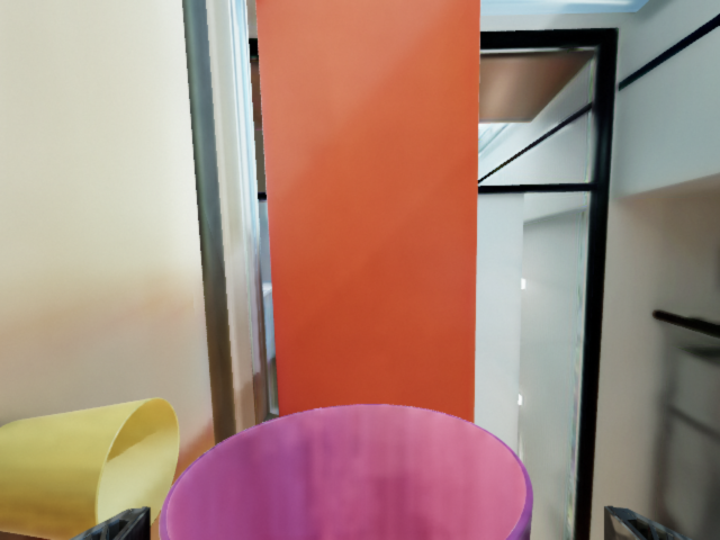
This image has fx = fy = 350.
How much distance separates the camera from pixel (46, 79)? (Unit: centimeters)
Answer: 23.2 cm.
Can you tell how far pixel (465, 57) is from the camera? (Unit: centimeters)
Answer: 47.4 cm.
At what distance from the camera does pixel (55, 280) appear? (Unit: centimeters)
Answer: 23.6 cm.
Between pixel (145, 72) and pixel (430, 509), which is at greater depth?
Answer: Pixel (145, 72).
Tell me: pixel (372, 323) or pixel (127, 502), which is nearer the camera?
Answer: Pixel (127, 502).
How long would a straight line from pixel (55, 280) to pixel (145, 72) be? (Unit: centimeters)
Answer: 22.7 cm.
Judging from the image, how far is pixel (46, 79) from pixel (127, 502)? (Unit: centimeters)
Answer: 28.0 cm.
